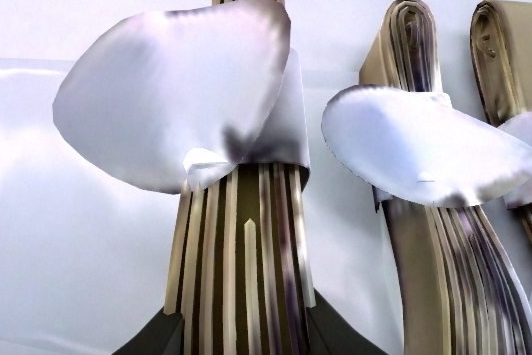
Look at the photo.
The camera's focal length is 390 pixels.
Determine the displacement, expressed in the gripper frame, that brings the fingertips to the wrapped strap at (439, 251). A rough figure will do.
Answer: right by 0.07 m, down by 0.01 m and forward by 0.03 m
